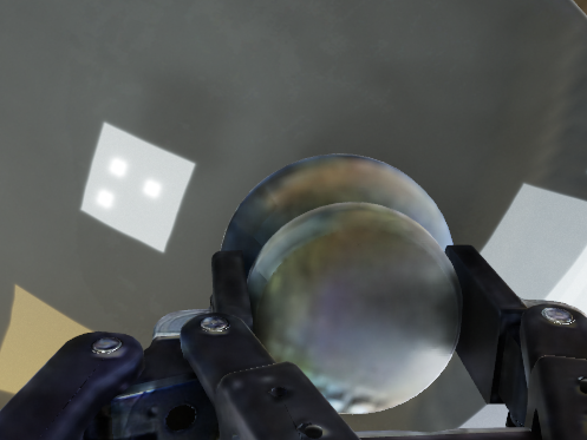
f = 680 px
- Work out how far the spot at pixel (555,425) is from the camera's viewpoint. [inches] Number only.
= 3.5
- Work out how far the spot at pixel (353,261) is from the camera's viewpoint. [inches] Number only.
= 5.7
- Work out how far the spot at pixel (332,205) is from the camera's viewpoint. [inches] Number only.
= 5.9
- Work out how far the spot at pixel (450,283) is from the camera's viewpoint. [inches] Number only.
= 5.9
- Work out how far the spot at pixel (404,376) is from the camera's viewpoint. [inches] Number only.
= 6.1
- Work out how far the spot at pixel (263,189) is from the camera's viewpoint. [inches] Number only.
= 6.5
